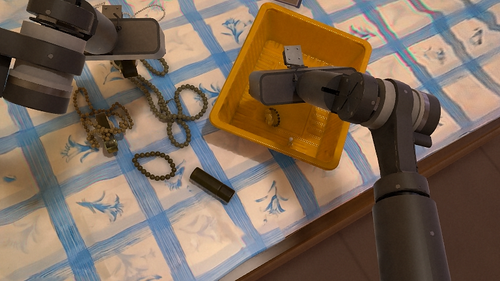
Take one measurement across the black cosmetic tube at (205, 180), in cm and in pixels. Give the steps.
Real span ≈ 4.9 cm
Endpoints: (192, 172), (218, 189)
Span in the image = √((218 - 192)² + (189 - 172)²) = 31 px
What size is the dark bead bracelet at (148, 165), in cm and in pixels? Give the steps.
Real span ≈ 6.4 cm
Endpoints: (134, 165), (175, 165)
Span in the image = 175 - 134 = 41 px
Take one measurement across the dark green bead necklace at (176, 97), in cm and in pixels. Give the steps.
Real span ≈ 8.5 cm
Endpoints: (155, 113), (194, 86)
Span in the image = √((194 - 155)² + (113 - 86)²) = 47 px
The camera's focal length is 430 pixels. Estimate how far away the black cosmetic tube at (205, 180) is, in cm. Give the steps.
Distance from the camera = focal length × real span / span in the image = 430 × 4.9 / 31 = 68.0 cm
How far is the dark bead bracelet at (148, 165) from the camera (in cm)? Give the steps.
Distance from the camera = focal length × real span / span in the image = 430 × 6.4 / 41 = 67.1 cm
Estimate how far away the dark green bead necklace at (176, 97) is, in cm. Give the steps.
Distance from the camera = focal length × real span / span in the image = 430 × 8.5 / 47 = 77.8 cm
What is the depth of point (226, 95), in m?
0.696
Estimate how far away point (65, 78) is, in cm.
39.8
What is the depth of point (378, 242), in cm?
39.9
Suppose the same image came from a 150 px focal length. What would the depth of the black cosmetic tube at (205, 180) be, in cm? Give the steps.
Distance from the camera = focal length × real span / span in the image = 150 × 4.9 / 31 = 23.7 cm
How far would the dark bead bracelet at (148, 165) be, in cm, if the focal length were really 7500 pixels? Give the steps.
Distance from the camera = focal length × real span / span in the image = 7500 × 6.4 / 41 = 1170.7 cm
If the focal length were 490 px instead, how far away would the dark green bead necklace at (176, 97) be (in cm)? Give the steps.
Distance from the camera = focal length × real span / span in the image = 490 × 8.5 / 47 = 88.6 cm
